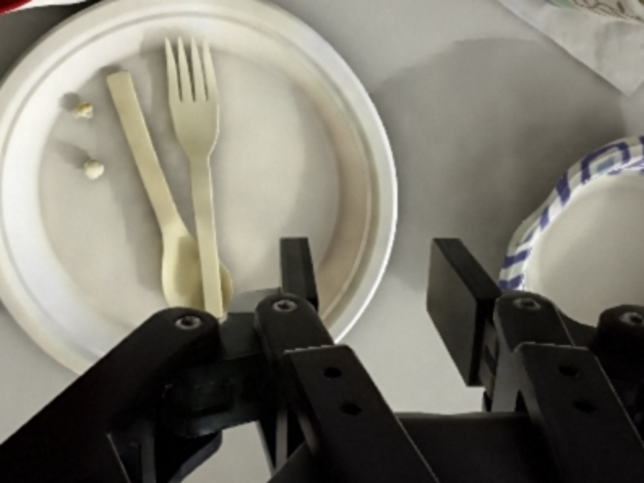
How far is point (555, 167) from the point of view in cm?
35.5

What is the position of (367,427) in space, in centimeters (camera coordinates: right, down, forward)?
(0.6, 2.4, 8.7)

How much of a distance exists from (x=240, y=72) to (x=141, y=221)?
98 mm

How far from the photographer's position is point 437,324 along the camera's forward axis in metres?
0.168

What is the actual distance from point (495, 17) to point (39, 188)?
0.256 metres

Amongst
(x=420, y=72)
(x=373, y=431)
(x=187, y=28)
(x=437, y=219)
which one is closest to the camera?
(x=373, y=431)

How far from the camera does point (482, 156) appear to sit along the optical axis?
13.75 inches

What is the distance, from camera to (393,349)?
15.10 inches

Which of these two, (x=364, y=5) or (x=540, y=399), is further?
(x=364, y=5)

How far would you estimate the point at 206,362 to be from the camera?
0.117 metres

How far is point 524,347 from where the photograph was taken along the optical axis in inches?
4.23

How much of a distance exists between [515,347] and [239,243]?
0.826 ft

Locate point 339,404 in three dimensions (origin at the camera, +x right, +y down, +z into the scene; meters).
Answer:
(0.002, 0.023, 0.091)

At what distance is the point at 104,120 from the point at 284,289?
22.7cm

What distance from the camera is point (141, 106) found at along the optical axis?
0.324 meters

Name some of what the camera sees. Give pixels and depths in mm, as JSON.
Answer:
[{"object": "beige fork", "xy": [198, 119], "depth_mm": 324}, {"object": "beige spoon", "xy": [188, 282], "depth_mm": 355}]

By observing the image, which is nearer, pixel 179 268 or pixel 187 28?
pixel 187 28

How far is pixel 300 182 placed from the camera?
34.4 centimetres
